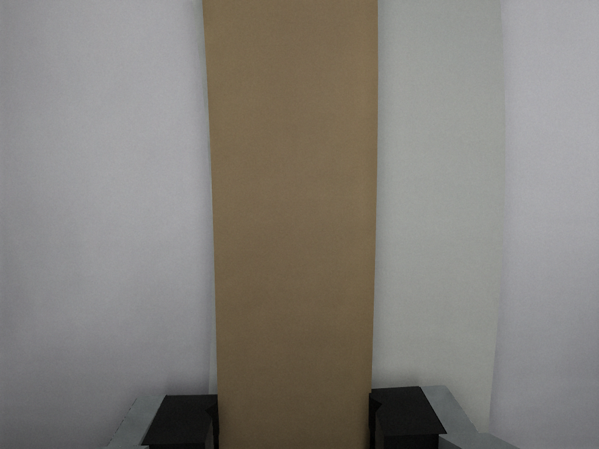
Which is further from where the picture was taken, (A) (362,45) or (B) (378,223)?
(B) (378,223)

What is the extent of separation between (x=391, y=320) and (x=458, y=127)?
0.144 feet

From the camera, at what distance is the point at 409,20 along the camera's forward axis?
3.70 inches

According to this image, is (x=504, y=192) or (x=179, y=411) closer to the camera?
(x=179, y=411)

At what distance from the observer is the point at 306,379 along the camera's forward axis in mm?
81

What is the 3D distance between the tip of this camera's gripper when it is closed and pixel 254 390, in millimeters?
14

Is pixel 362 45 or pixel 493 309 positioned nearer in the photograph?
pixel 362 45

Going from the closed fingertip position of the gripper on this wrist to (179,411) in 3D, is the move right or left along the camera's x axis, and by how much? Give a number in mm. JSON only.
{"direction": "left", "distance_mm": 19}

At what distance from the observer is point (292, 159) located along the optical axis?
0.075 metres

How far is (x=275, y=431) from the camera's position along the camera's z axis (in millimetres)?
82

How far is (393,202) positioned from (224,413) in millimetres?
53

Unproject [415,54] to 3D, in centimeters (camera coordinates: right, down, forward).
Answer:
(2.4, -3.5, 9.5)

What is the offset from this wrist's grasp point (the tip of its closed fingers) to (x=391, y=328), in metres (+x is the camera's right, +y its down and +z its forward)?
(0.021, -0.015, 0.014)

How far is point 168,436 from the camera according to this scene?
2.75 inches

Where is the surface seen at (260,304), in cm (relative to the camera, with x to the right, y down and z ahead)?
(-0.7, 1.4, 7.8)

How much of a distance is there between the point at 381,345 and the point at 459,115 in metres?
0.052

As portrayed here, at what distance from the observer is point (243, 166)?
0.245ft

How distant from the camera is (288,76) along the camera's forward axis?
0.073 meters

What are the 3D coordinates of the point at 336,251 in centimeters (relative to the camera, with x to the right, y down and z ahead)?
(0.6, 0.4, 7.7)

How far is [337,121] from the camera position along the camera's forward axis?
0.074 m

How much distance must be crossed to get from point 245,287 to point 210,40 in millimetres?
40

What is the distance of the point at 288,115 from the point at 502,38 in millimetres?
53

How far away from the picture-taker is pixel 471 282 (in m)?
0.101
